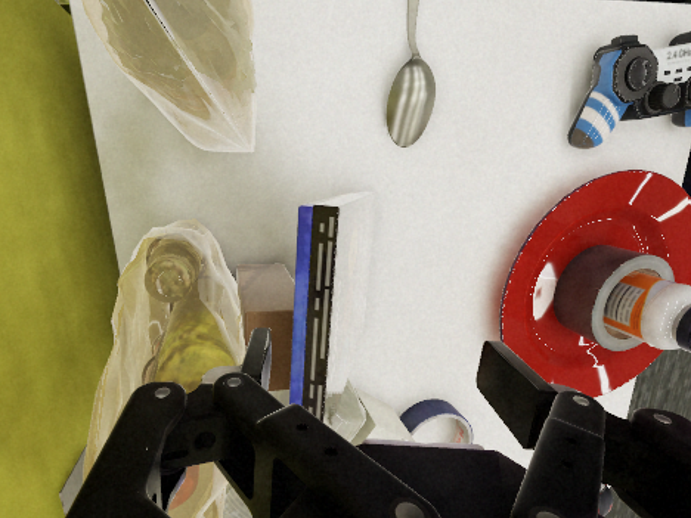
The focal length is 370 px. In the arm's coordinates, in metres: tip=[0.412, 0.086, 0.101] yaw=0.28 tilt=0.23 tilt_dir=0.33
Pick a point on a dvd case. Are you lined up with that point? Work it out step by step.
Dvd case: pixel (329, 228)
Spot straight below the gripper: (339, 304)
Error right in the picture: about -0.014 m
Error up in the picture: about 0.046 m
Picture right, in the arm's axes = (cos(yaw), sin(yaw)) = (cos(0.28), sin(0.28)) = (0.961, 0.276)
Picture up, in the arm's axes = (-sin(yaw), cos(yaw)) = (-0.276, 0.961)
Move = error right * picture right + error up * picture up = -0.014 * (0.961, 0.276) + 0.046 * (-0.276, 0.961) = (-0.026, 0.040) m
Target = tip + move = (0.412, 0.086) + (-0.026, 0.040) = (0.386, 0.126) m
Distance to move = sqrt((-0.026)^2 + 0.040^2) = 0.048 m
Lined up (within 0.02 m)? 0.048 >= 0.02, so no
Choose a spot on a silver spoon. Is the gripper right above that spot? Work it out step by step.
Silver spoon: pixel (412, 114)
Spot straight below the gripper: (339, 304)
Error right in the picture: about 0.094 m
Error up in the picture: about 0.121 m
Picture right, in the arm's axes = (cos(yaw), sin(yaw)) = (cos(0.28), sin(0.28)) = (0.961, 0.276)
Picture up, in the arm's axes = (-sin(yaw), cos(yaw)) = (-0.276, 0.961)
Move = error right * picture right + error up * picture up = 0.094 * (0.961, 0.276) + 0.121 * (-0.276, 0.961) = (0.057, 0.142) m
Target = tip + move = (0.412, 0.086) + (0.057, 0.142) = (0.469, 0.228) m
Distance to move = sqrt(0.057^2 + 0.142^2) = 0.153 m
Lined up (within 0.02 m)? 0.153 >= 0.02, so no
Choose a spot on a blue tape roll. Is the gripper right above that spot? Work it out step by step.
Blue tape roll: pixel (431, 408)
Spot straight below the gripper: (339, 304)
Error right in the picture: about 0.158 m
Error up in the picture: about -0.169 m
Picture right, in the arm's axes = (cos(yaw), sin(yaw)) = (cos(0.28), sin(0.28)) = (0.961, 0.276)
Picture up, in the arm's axes = (-sin(yaw), cos(yaw)) = (-0.276, 0.961)
Move = error right * picture right + error up * picture up = 0.158 * (0.961, 0.276) + (-0.169) * (-0.276, 0.961) = (0.198, -0.119) m
Target = tip + move = (0.412, 0.086) + (0.198, -0.119) = (0.610, -0.033) m
Distance to move = sqrt(0.198^2 + (-0.119)^2) = 0.231 m
Lined up (within 0.02 m)? 0.231 >= 0.02, so no
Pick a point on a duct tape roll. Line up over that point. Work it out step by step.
Duct tape roll: pixel (589, 266)
Spot straight below the gripper: (339, 304)
Error right in the picture: about 0.305 m
Error up in the picture: about -0.009 m, after correcting for the viewing angle (in raw pixels, the point is above the landing spot)
Picture right, in the arm's axes = (cos(yaw), sin(yaw)) = (cos(0.28), sin(0.28)) = (0.961, 0.276)
Picture up, in the arm's axes = (-sin(yaw), cos(yaw)) = (-0.276, 0.961)
Move = error right * picture right + error up * picture up = 0.305 * (0.961, 0.276) + (-0.009) * (-0.276, 0.961) = (0.296, 0.076) m
Target = tip + move = (0.412, 0.086) + (0.296, 0.076) = (0.708, 0.162) m
Distance to move = sqrt(0.296^2 + 0.076^2) = 0.306 m
Lined up already (within 0.02 m)? 0.306 >= 0.02, so no
